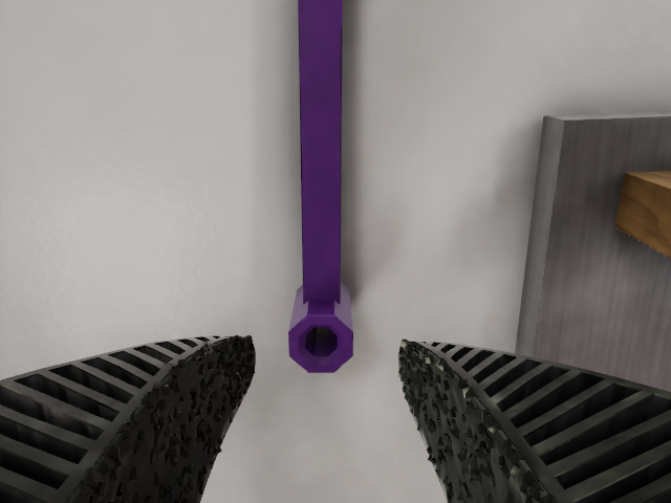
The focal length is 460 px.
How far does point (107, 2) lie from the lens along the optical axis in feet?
0.307

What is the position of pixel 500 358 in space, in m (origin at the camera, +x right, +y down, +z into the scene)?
(0.025, 0.016, 0.070)

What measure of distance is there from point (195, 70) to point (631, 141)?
9.1cm

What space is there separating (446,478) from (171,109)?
0.089m

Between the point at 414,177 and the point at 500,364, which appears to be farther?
the point at 414,177

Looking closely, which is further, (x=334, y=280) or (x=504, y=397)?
(x=334, y=280)

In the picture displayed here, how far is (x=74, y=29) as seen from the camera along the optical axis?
0.313ft

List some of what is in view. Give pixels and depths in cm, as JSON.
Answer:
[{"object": "purple hooked bar", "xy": [309, 335], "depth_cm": 10.2}]

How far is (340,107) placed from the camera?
0.290ft

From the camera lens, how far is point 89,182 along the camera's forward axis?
107 millimetres

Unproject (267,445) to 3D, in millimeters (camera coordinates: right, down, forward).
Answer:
(-20, 56, 135)

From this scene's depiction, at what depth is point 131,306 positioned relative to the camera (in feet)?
0.388

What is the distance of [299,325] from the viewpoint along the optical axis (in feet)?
0.303

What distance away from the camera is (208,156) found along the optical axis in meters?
0.105

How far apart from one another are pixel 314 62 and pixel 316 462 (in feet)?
0.360

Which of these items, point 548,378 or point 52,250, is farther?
point 52,250

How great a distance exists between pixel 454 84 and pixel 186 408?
0.082m

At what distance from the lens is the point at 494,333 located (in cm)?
12.2
